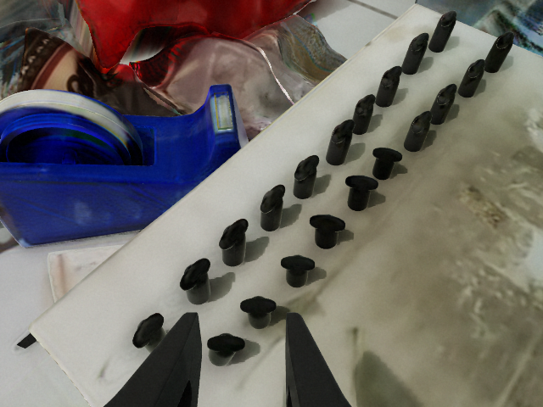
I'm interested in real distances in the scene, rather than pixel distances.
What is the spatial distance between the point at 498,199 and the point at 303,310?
0.361 feet

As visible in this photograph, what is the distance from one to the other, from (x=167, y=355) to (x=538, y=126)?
0.234 metres

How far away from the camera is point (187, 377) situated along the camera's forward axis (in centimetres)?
9.0

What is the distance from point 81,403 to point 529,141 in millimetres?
291

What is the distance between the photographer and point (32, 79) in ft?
1.061

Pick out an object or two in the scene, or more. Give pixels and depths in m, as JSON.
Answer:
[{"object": "black peg", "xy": [423, 127], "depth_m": 0.212}]

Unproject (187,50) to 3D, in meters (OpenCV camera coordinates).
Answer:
(-0.072, -0.132, 0.374)

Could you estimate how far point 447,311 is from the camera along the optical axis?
18.0 centimetres

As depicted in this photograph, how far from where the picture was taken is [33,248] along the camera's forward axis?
0.313m

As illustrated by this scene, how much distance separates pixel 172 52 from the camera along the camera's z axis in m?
0.378

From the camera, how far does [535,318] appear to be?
0.583 ft

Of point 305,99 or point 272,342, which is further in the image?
point 305,99

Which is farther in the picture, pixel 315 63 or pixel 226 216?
pixel 315 63

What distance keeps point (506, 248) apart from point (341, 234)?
73 mm

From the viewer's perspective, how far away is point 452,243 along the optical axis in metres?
0.197

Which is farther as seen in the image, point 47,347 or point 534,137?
point 534,137

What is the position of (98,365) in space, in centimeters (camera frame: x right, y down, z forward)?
(-6.7, 6.3, 17.0)

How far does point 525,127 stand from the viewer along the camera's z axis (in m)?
0.234
